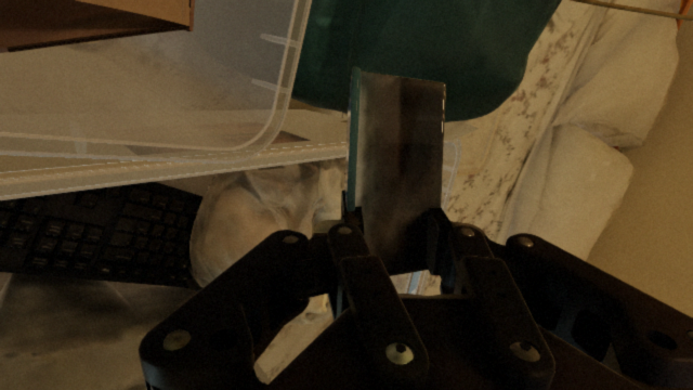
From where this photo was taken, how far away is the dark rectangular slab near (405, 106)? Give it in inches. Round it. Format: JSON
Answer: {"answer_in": 6}
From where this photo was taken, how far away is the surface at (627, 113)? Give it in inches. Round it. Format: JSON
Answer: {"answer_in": 45}
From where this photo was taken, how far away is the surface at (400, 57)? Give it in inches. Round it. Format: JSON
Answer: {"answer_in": 10}
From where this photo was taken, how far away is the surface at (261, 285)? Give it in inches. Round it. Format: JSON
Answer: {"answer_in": 4}
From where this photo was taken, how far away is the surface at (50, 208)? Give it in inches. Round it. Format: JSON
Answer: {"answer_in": 15}
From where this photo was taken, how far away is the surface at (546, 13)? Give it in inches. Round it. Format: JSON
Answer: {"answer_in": 8}
